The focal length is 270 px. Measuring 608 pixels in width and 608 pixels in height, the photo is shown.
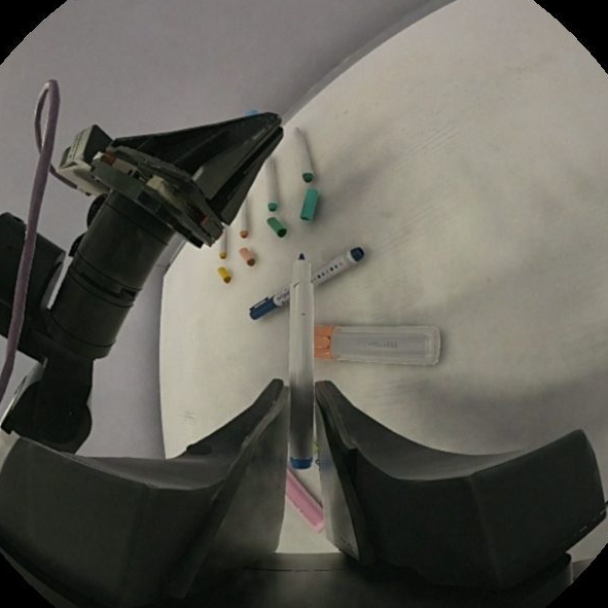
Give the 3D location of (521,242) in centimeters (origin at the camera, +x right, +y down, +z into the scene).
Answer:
(12.5, -3.6, 11.5)

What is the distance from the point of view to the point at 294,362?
12.3cm

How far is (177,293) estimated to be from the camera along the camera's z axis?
556 mm

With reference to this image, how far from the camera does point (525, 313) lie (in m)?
0.11

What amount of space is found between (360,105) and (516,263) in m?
0.23

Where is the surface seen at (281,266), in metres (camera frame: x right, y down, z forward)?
(-0.024, -0.039, 0.277)

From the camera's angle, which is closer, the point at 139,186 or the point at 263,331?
the point at 139,186

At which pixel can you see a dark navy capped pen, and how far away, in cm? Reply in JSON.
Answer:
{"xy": [340, 265], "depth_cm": 20.4}

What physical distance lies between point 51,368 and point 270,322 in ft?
0.68

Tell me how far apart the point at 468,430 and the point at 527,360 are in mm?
52

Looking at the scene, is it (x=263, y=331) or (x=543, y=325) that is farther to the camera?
(x=263, y=331)

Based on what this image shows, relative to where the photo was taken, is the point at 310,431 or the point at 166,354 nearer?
the point at 310,431

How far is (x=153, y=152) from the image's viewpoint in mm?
140

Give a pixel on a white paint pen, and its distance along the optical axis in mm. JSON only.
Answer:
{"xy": [306, 163], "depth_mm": 261}

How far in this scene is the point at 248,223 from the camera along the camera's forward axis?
349 millimetres

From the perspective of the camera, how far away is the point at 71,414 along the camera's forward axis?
11.4 centimetres

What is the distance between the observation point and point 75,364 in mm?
132

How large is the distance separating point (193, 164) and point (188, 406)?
41.7cm

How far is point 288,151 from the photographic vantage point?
0.31 metres
